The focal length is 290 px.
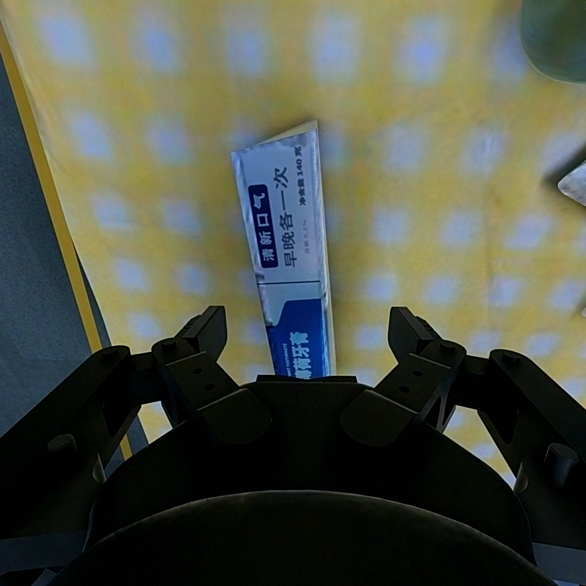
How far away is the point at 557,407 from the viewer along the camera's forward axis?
0.073m

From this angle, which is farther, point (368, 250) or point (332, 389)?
point (368, 250)

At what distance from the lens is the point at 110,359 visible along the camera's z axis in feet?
0.320

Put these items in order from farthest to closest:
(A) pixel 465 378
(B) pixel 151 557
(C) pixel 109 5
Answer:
(C) pixel 109 5, (A) pixel 465 378, (B) pixel 151 557

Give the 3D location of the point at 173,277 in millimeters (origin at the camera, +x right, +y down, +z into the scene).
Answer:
(-107, -14, 260)

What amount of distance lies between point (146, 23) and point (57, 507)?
0.242 m

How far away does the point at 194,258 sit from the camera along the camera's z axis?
249mm

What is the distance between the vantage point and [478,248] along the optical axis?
0.755 feet

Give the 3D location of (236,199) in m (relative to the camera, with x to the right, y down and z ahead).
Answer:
(-0.044, -0.073, 0.223)

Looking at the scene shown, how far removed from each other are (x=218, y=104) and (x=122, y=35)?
0.219 feet

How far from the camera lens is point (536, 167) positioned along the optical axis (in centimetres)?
19.8

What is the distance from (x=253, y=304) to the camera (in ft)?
0.883

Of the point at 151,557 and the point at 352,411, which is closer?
the point at 151,557

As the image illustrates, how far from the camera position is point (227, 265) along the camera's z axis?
0.824 feet

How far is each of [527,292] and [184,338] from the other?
0.283 metres

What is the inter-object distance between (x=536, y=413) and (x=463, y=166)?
7.40 inches

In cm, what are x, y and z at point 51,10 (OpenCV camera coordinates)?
(-14.7, -17.3, 17.3)

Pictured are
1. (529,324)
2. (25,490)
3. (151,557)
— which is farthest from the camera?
(529,324)

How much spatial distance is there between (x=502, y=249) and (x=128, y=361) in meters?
0.269

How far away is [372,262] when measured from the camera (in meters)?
0.241

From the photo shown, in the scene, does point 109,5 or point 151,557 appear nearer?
point 151,557

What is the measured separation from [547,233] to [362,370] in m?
0.200

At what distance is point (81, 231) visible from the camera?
243 millimetres
